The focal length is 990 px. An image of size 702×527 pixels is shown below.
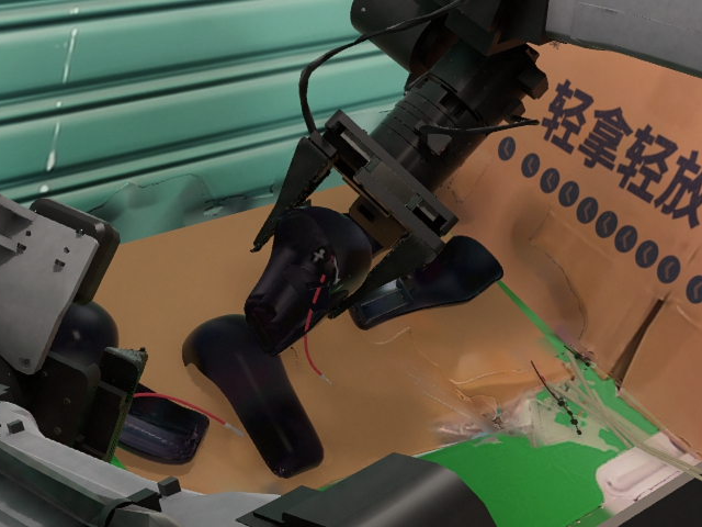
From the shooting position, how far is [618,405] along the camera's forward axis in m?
0.84

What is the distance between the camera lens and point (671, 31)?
1.699 ft

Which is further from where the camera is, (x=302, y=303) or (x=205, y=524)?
(x=302, y=303)

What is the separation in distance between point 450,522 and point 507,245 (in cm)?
76.9

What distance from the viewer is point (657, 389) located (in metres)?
0.83

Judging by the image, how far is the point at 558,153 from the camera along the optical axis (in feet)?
2.85

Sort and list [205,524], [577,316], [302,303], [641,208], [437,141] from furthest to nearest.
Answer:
[577,316] → [641,208] → [302,303] → [437,141] → [205,524]

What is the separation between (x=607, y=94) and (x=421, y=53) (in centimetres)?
24.5

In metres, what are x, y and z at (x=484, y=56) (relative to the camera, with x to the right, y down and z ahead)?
(0.082, -0.128, 0.613)

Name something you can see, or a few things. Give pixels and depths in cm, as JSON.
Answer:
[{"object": "wired black housing", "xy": [309, 249], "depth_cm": 64.5}, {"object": "translucent strips", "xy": [613, 423], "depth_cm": 82.2}]

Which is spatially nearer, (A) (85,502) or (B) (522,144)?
(A) (85,502)

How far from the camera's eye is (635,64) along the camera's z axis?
80.1cm

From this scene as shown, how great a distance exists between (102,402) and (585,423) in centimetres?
46.4

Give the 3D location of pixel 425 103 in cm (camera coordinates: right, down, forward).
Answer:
(4.6, -9.9, 61.6)

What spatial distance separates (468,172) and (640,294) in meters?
0.21

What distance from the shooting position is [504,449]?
0.78 metres

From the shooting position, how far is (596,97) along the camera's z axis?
2.729 feet

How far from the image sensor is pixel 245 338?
0.75 metres
